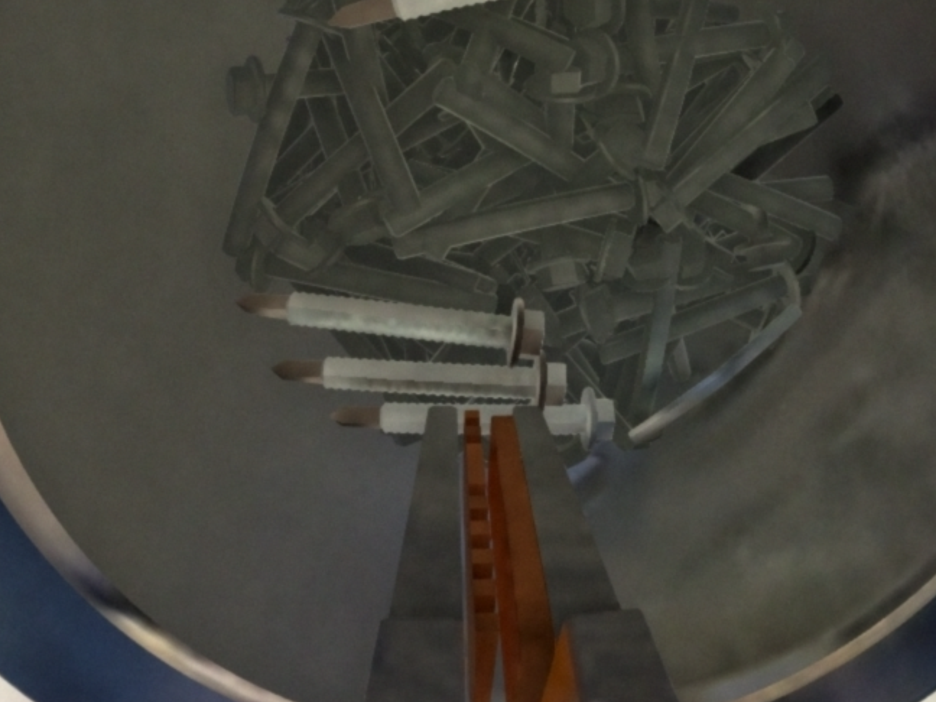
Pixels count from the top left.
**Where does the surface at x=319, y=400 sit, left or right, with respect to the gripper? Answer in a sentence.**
I'm going with left.

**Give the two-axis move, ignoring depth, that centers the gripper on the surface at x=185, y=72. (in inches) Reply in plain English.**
1.8 inches to the left and 2.2 inches up in the gripper frame.

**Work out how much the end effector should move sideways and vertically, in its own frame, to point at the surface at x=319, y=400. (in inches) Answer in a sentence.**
The in-plane displacement from the gripper axis to the surface at x=319, y=400 amounts to 1.3 inches to the left and 0.4 inches down.

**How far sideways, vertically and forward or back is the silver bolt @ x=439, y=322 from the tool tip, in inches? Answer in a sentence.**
I'd say 0.3 inches to the left, 0.5 inches up and 0.8 inches forward.

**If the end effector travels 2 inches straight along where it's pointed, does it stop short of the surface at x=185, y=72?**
No.

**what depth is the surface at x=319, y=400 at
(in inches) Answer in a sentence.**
That's 4.4 inches.

